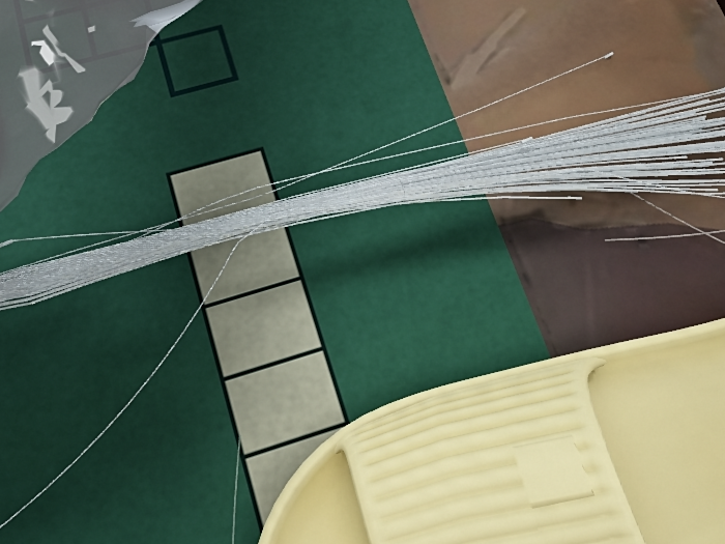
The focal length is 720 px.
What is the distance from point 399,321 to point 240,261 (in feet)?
0.229

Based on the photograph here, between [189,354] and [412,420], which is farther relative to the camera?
[189,354]

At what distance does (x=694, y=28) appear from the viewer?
1.114 feet

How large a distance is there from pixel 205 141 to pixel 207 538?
0.163m

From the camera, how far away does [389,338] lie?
0.943 feet

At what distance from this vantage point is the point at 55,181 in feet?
1.013

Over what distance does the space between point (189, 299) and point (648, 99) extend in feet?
0.727

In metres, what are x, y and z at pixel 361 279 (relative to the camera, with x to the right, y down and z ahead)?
(0.000, 0.003, 0.296)

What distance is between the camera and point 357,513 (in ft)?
0.819

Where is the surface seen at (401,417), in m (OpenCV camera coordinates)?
(0.013, 0.050, 0.249)

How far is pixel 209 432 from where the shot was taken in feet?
0.901

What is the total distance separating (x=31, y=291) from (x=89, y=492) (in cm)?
8.2

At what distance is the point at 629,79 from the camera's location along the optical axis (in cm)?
33.0

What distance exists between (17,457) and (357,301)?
14.1 centimetres

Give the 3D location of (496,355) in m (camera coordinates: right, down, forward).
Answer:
(0.053, 0.033, 0.285)

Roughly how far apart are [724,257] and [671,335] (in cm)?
6.2

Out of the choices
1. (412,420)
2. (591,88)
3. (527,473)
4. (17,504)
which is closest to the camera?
(527,473)

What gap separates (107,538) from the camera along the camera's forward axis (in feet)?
0.859

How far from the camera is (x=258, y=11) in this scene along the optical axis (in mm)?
339

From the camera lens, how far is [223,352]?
0.285 m

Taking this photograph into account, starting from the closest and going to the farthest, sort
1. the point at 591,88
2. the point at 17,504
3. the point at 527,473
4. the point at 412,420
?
the point at 527,473
the point at 412,420
the point at 17,504
the point at 591,88

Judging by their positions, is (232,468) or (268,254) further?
(268,254)

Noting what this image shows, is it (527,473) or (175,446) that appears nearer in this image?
(527,473)
